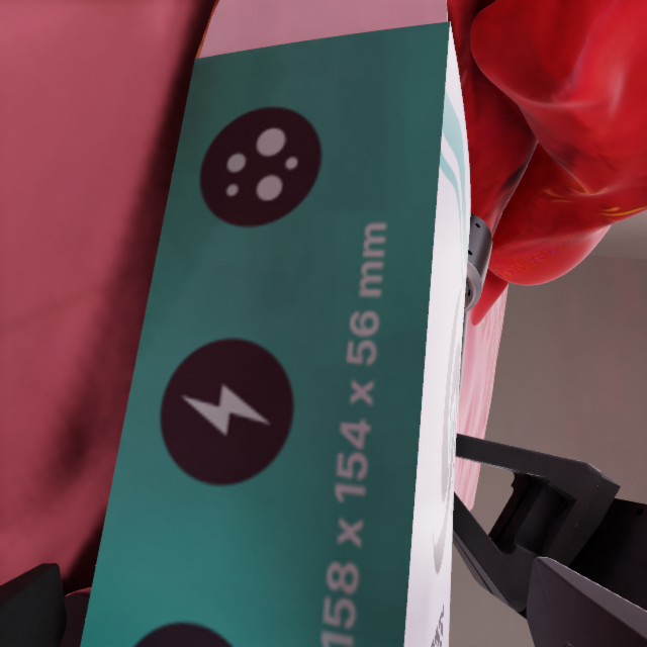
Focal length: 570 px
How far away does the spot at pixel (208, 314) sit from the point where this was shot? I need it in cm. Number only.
10.8
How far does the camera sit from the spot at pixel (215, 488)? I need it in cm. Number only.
9.9
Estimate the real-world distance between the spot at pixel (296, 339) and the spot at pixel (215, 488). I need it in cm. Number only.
3.0
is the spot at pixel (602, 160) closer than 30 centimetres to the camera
no
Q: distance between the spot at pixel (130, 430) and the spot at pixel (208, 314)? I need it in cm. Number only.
2.6
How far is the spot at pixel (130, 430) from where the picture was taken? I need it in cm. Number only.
10.7
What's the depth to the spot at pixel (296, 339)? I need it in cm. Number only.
10.2
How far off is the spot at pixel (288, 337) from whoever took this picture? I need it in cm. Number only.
10.2
